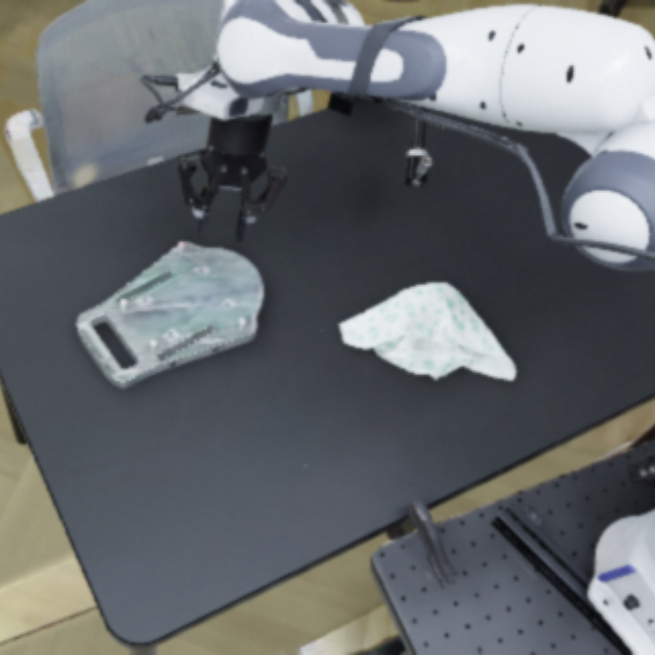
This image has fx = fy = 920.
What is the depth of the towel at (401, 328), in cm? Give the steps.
True span ~ 22.3 cm
Opposite edges: (340, 327), (491, 331)
Span in pixels = sqrt((491 - 340)**2 + (331 - 327)**2) = 151 px
Depth = focal length * true span / span in pixels = 920 * 22.3 / 151 = 135.9 cm
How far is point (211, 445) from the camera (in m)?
1.266
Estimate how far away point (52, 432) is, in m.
1.256
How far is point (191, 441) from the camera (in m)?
1.267
